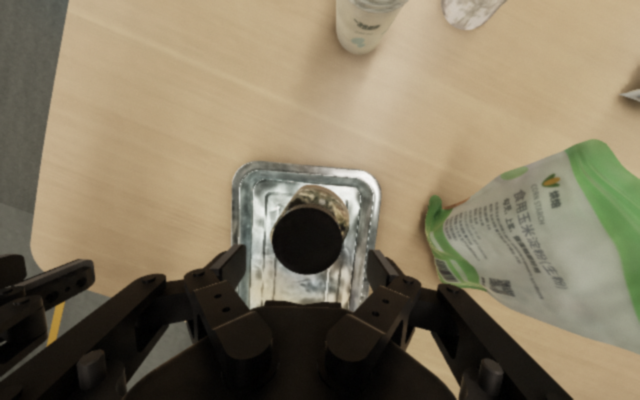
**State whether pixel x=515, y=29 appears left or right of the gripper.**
For pixel x=515, y=29, it's right.

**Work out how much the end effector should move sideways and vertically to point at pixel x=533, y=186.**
Approximately 17.0 centimeters right and 5.0 centimeters up.

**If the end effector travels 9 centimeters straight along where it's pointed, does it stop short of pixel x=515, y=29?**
yes

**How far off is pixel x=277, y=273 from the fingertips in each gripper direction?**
Head 4.8 centimeters left, 8.4 centimeters down and 12.9 centimeters forward.

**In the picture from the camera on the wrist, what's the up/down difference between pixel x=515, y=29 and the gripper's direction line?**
22.5 centimeters up in the wrist view.

